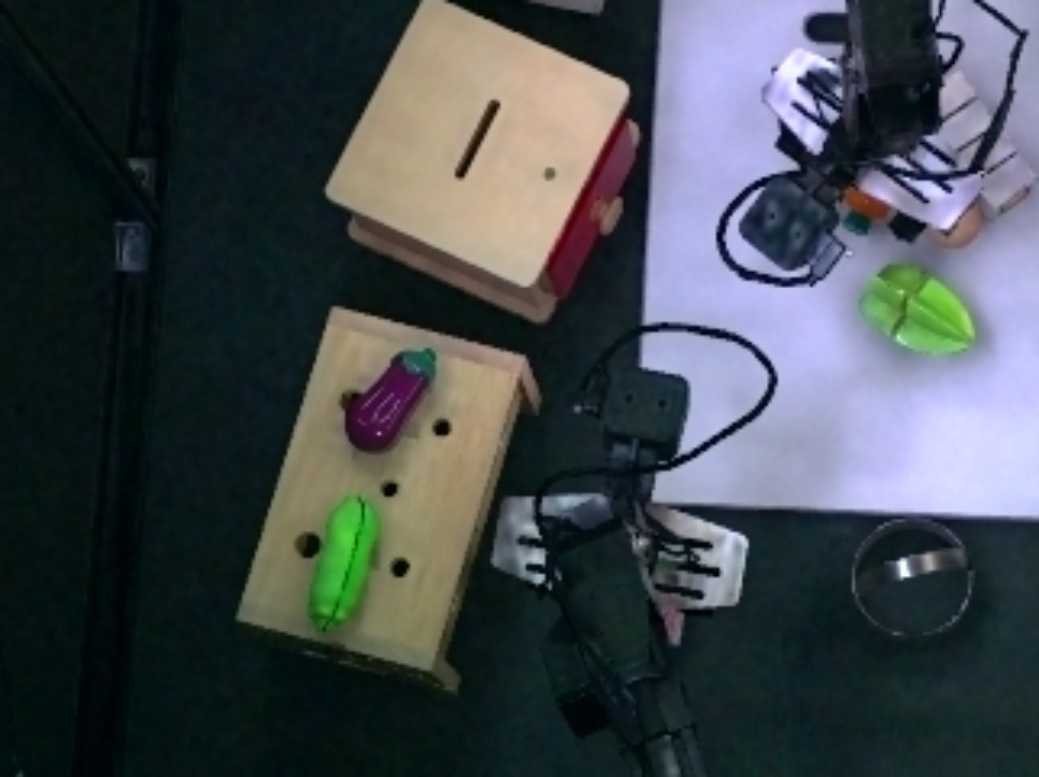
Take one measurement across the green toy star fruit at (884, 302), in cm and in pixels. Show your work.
True size ~ 4.7 cm
Opposite edges: (871, 325), (907, 264)
Size in pixels = sqrt((907 - 871)**2 + (325 - 264)**2) = 71 px
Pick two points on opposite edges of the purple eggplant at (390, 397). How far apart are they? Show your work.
True size ~ 7.5 cm
Opposite edges: (358, 447), (424, 348)
Size in pixels = sqrt((424 - 358)**2 + (447 - 348)**2) = 119 px
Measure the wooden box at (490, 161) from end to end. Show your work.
True size ~ 17.5 cm
Opposite edges: (368, 106), (616, 219)
Size in pixels = sqrt((616 - 368)**2 + (219 - 106)**2) = 273 px
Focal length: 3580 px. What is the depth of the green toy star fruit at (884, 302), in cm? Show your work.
Distance from the camera = focal length * true size / size in pixels = 3580 * 4.7 / 71 = 237.0 cm
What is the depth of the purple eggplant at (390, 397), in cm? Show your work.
Distance from the camera = focal length * true size / size in pixels = 3580 * 7.5 / 119 = 225.6 cm
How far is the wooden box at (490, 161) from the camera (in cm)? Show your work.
Distance from the camera = focal length * true size / size in pixels = 3580 * 17.5 / 273 = 229.5 cm
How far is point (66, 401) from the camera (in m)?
2.229
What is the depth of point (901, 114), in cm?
217.6
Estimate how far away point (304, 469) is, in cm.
223.0
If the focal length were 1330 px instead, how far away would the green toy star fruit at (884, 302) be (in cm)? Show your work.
Distance from the camera = focal length * true size / size in pixels = 1330 * 4.7 / 71 = 88.0 cm
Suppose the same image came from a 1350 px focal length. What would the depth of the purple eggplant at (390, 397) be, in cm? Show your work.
Distance from the camera = focal length * true size / size in pixels = 1350 * 7.5 / 119 = 85.1 cm
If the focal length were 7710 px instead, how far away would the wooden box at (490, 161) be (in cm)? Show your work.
Distance from the camera = focal length * true size / size in pixels = 7710 * 17.5 / 273 = 494.2 cm
